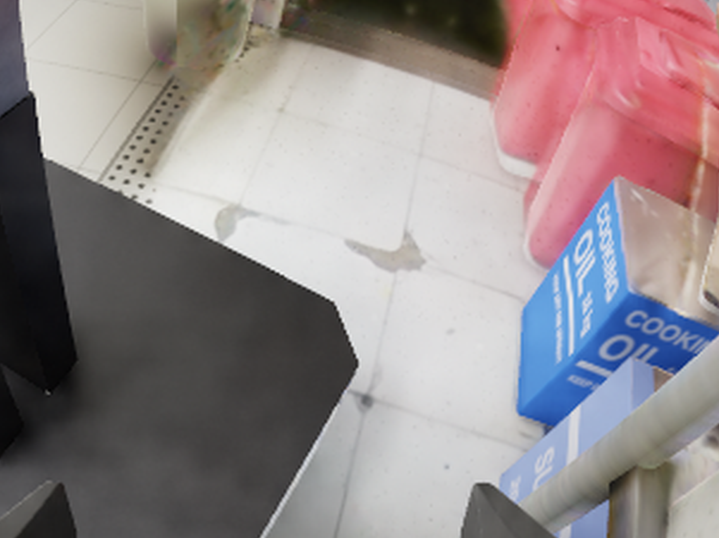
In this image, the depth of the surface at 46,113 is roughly 1.2 m.
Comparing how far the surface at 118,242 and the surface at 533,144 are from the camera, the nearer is the surface at 118,242.
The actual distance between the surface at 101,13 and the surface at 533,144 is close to 1.1 m.
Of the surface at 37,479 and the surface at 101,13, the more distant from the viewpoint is the surface at 101,13.
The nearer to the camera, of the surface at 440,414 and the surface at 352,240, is the surface at 440,414.
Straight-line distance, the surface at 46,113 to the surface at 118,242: 0.6 m.
